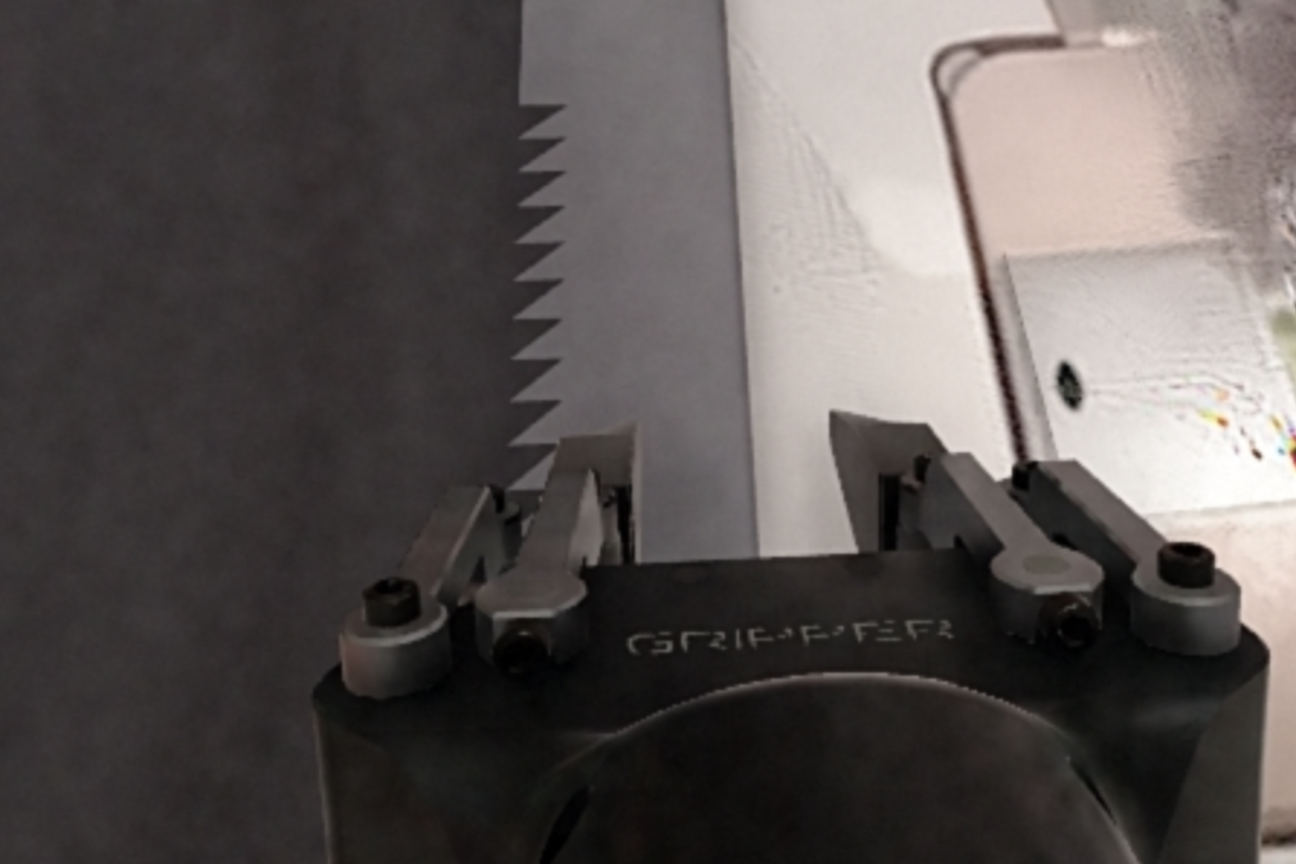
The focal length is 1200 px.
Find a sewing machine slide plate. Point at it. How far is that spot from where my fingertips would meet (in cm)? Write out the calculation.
Where the fingertips would meet: at (734, 422), depth ~ 23.3 cm
Sewing machine slide plate: at (1172, 326), depth ~ 26.3 cm
Ahead = object depth - fingertip depth = 26.3 - 23.3 = 3.0 cm
Right of the fingertips ~ 9.6 cm
Down from the fingertips ~ -1.7 cm
Straight-line distance = sqrt(ahead**2 + right**2 + down**2) = sqrt(3.0**2 + 9.6**2 + (-1.7)**2) = 10.2 cm
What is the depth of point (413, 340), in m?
0.250
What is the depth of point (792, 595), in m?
0.131
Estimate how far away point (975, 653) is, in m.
0.117
